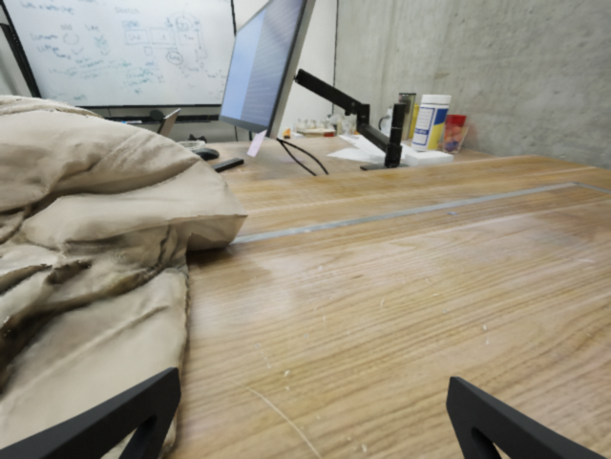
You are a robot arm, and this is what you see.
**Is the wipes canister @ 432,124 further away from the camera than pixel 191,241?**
yes

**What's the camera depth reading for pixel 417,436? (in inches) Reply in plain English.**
The camera is 6.9 inches from pixel 417,436.

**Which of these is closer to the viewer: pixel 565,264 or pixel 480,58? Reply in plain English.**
Pixel 565,264 sits closer.

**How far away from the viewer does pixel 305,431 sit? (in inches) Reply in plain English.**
That's 7.0 inches.

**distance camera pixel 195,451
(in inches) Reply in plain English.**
The camera is 6.6 inches from pixel 195,451.

